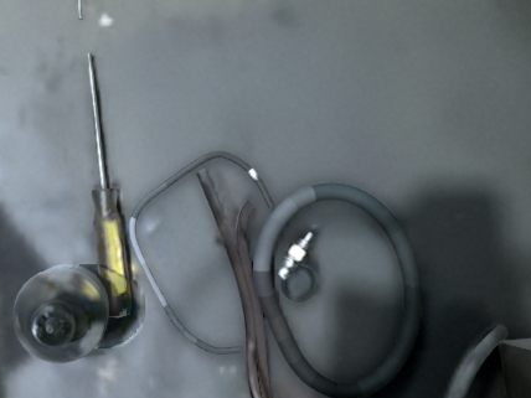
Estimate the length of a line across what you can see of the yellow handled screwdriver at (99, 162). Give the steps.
Physical span ≈ 19.4 cm
Edge pixels: (87, 53), (118, 317)
Span in the image = sqrt((118 - 87)^2 + (317 - 53)^2) = 266 px
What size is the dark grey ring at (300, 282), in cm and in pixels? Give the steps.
Physical span ≈ 2.7 cm
Edge pixels: (286, 297), (312, 271)
Span in the image = sqrt((312 - 286)^2 + (297 - 271)^2) = 37 px
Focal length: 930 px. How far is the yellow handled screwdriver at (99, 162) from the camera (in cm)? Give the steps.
Depth = focal length * physical span / span in the image = 930 * 19.4 / 266 = 67.8 cm
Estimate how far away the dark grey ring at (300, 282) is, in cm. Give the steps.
Depth = focal length * physical span / span in the image = 930 * 2.7 / 37 = 67.9 cm
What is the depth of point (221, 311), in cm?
69.2
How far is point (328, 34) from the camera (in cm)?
69.8
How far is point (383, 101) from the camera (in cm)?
69.8
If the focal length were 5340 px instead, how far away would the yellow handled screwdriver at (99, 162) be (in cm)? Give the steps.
Depth = focal length * physical span / span in the image = 5340 * 19.4 / 266 = 389.5 cm
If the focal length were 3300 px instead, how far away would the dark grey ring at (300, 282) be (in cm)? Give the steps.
Depth = focal length * physical span / span in the image = 3300 * 2.7 / 37 = 240.8 cm
